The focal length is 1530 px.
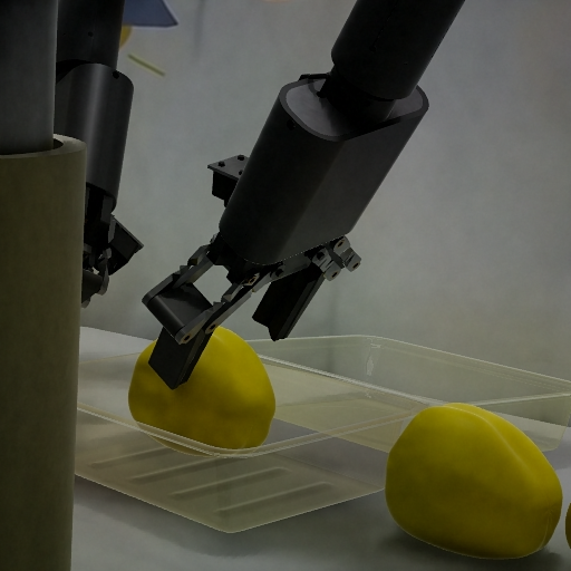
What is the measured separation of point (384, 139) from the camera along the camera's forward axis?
792 millimetres

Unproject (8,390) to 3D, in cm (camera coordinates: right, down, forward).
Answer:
(-7.4, 2.8, 40.8)

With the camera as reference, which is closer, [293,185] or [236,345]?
[293,185]

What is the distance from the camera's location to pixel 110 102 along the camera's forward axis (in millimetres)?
968

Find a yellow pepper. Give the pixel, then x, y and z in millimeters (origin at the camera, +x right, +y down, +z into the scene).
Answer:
(477,507), at (95, 110, 752)

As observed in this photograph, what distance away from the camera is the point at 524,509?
0.748 m

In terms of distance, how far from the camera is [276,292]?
925 mm

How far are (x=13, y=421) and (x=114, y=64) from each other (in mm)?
645

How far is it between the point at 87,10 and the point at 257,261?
0.994 ft

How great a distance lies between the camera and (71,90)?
97.1cm

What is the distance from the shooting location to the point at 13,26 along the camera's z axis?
1.329 feet

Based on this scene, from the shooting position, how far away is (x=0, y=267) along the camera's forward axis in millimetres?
399

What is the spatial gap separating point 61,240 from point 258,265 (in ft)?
1.335

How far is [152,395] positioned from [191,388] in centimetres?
3.0

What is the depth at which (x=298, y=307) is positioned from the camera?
92.1 cm

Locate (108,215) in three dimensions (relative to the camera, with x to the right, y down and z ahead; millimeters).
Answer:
(-108, -43, 933)

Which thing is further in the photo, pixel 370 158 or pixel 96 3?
pixel 96 3
